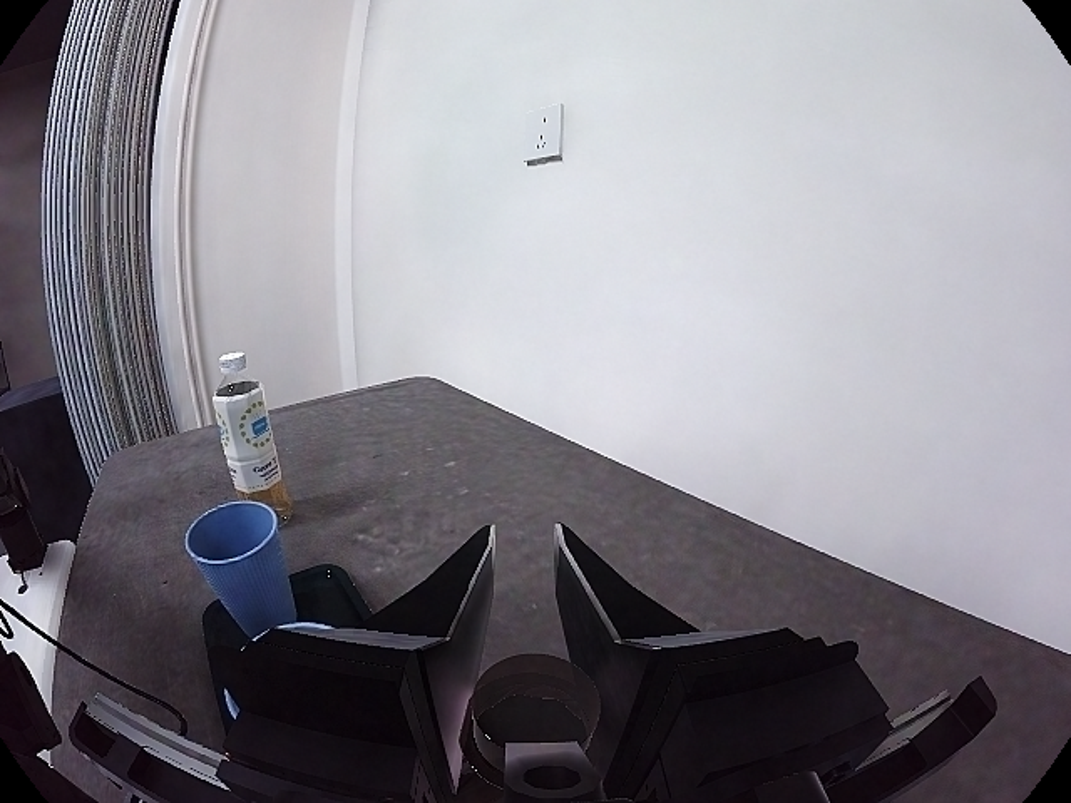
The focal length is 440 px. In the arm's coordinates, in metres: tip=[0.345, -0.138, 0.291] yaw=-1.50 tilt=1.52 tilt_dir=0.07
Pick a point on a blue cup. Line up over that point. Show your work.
Blue cup: at (218, 547)
Spot straight below the gripper: (523, 791)
Gap right in the picture ≈ -0.262 m
Gap up in the picture ≈ 0.136 m
Picture right, in the arm's axes = (cos(yaw), sin(yaw)) = (cos(-1.50), sin(-1.50)) = (0.071, -0.997)
Picture up, in the arm's axes = (-sin(yaw), cos(yaw)) = (0.997, 0.071)
Move = gap right × picture right + gap up × picture up = -0.262 × (0.071, -0.997) + 0.136 × (0.997, 0.071) = (0.117, 0.271) m
New position = tip + move = (0.345, -0.138) + (0.117, 0.271) = (0.462, 0.133) m
Length of the move = √(0.117² + 0.271²) = 0.295 m
Lined up already (within 0.02 m)? 0.295 ≥ 0.02, so no
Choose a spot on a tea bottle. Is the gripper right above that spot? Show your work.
Tea bottle: at (246, 465)
Spot straight below the gripper: (523, 791)
Gap right in the picture ≈ -0.304 m
Gap up in the picture ≈ 0.262 m
Picture right, in the arm's axes = (cos(yaw), sin(yaw)) = (cos(-1.50), sin(-1.50)) = (0.071, -0.997)
Picture up, in the arm's axes = (-sin(yaw), cos(yaw)) = (0.997, 0.071)
Move = gap right × picture right + gap up × picture up = -0.304 × (0.071, -0.997) + 0.262 × (0.997, 0.071) = (0.240, 0.322) m
New position = tip + move = (0.345, -0.138) + (0.240, 0.322) = (0.585, 0.184) m
Length of the move = √(0.240² + 0.322²) = 0.402 m
Lined up (within 0.02 m)? 0.402 ≥ 0.02, so no
